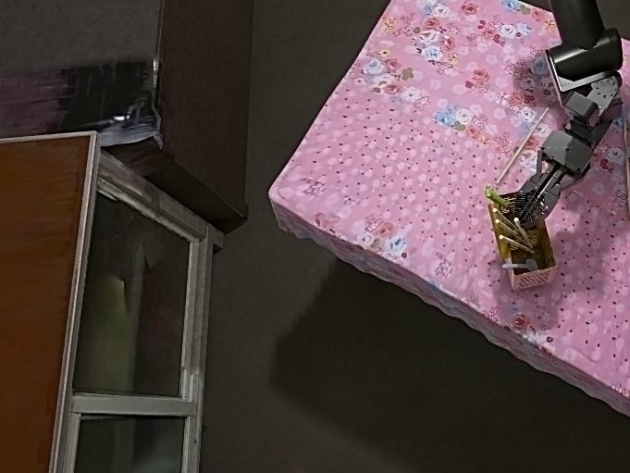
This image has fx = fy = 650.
Q: Which is closest to the camera between the spot at pixel [525, 90] and the spot at pixel [83, 75]?
A: the spot at pixel [525, 90]
Q: Which is closer to where the photo was taken from, the spot at pixel [111, 211] or the spot at pixel [588, 338]?
A: the spot at pixel [588, 338]
Q: How far away from the viewer does the spot at pixel [52, 418] sit?
A: about 1.38 meters
Q: the depth at the spot at pixel [347, 99]?
A: about 1.42 meters
